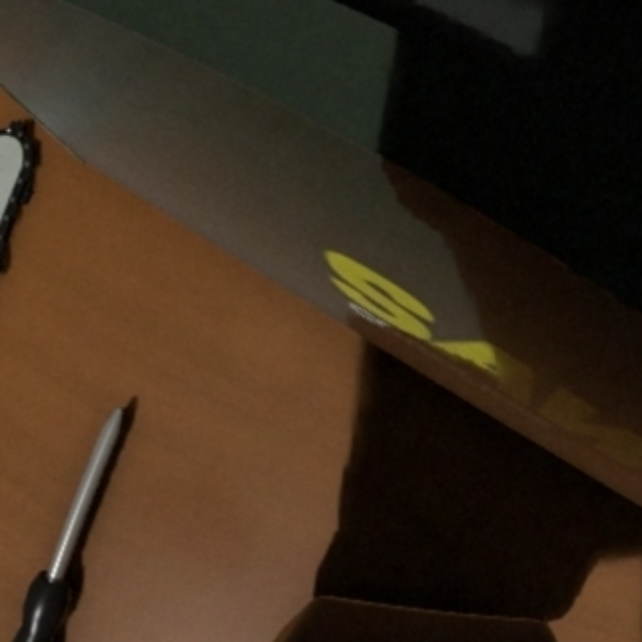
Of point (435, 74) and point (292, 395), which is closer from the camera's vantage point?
point (435, 74)

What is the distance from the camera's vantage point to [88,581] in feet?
0.524

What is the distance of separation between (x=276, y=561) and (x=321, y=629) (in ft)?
0.148

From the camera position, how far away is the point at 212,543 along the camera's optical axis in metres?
0.158

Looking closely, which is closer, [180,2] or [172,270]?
[180,2]

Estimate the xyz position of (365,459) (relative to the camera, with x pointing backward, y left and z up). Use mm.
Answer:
(-157, -12, -37)

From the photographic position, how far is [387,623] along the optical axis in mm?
118

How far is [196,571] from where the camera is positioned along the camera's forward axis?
157 mm

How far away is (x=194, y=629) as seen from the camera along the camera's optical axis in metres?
0.154

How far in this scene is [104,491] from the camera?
0.537 feet

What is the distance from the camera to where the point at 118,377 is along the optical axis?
0.169m

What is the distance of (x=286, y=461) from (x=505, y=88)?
131 mm

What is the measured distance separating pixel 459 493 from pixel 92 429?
106 mm

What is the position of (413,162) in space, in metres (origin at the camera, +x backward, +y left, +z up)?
(-0.043, -0.007, 0.012)

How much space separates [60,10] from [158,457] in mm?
132

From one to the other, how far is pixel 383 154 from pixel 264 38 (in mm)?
15

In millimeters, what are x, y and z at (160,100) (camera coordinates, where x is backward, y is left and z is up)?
(-64, 19, 25)

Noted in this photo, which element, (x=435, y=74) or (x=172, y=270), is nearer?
(x=435, y=74)

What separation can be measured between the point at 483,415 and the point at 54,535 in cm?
13.1

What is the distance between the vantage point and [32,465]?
0.167m

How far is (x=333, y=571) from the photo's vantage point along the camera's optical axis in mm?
153
